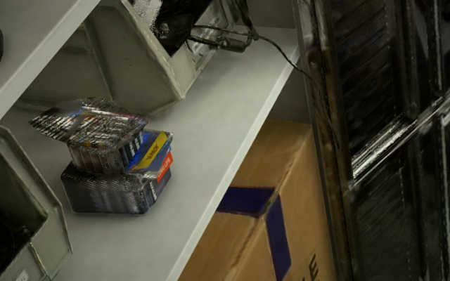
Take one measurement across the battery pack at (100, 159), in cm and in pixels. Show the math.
Physical span ≈ 12.5 cm
Endpoints: (99, 213), (102, 97)
Apparent span = √((102 - 99)² + (213 - 97)²) = 116 px
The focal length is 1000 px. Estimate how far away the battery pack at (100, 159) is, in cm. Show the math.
Depth = focal length × physical span / apparent span = 1000 × 12.5 / 116 = 107.8 cm
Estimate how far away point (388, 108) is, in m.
1.40
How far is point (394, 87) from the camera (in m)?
1.39
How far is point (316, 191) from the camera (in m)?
1.35
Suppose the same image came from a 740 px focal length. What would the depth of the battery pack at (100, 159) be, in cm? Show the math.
Depth = focal length × physical span / apparent span = 740 × 12.5 / 116 = 79.7 cm
